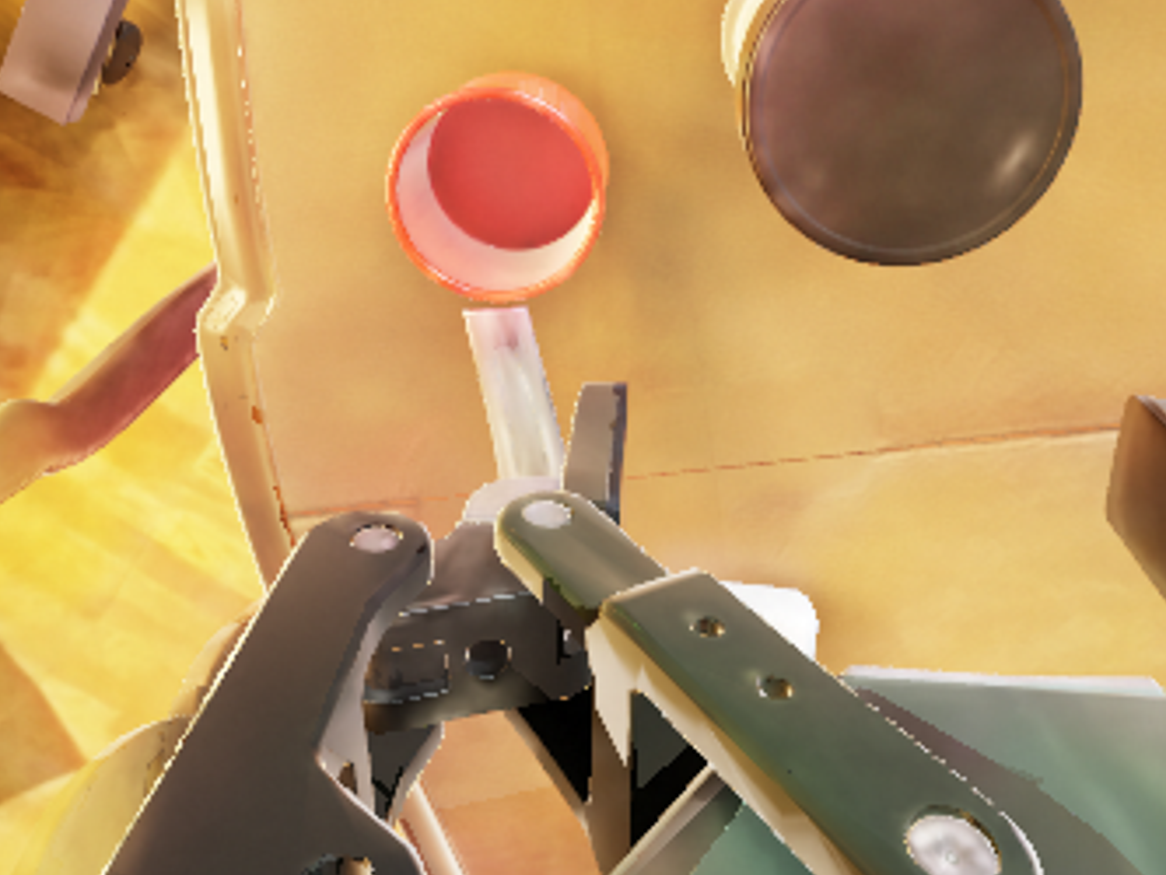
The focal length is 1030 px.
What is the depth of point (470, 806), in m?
0.351
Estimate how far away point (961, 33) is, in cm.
14.7
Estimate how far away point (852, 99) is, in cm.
15.0
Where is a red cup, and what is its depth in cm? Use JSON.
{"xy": [498, 159], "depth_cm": 27.0}
